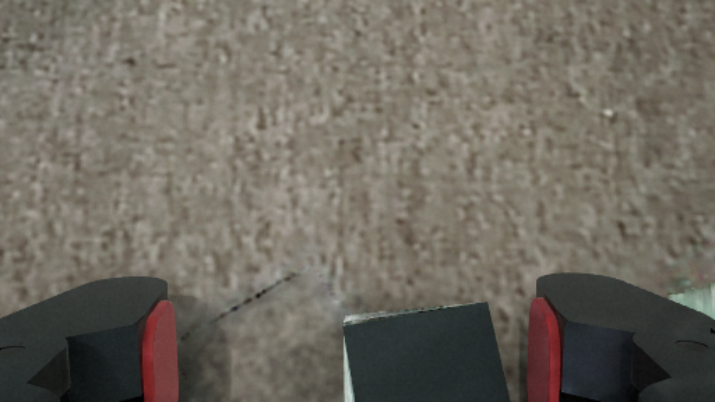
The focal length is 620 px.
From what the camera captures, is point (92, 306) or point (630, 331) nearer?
point (630, 331)

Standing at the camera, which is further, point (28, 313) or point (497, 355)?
point (497, 355)

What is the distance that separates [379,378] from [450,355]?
2.3cm

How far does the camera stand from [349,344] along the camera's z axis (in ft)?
0.620

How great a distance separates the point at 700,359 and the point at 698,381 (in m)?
0.011

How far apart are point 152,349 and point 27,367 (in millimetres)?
36

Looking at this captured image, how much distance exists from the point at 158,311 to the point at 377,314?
7.7 cm

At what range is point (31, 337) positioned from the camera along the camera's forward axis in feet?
0.423

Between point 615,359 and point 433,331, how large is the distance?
0.208 ft

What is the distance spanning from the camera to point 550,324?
0.149 m

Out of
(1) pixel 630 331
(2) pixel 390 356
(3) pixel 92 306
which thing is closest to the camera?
(1) pixel 630 331

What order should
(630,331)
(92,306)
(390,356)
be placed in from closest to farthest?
(630,331), (92,306), (390,356)

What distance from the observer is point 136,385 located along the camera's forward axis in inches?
5.63

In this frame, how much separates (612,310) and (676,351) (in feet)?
0.100

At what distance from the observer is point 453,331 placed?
190mm

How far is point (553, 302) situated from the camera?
0.512 ft

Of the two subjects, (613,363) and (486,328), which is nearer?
(613,363)

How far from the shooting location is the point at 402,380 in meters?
0.186

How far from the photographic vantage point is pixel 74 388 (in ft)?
0.444

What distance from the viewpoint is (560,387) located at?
145mm

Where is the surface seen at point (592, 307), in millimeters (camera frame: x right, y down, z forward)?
(58, 26, 151)

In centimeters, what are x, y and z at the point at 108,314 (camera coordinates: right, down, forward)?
(-6.0, 2.7, 14.9)

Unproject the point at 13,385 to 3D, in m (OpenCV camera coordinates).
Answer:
(-0.059, 0.032, 0.105)
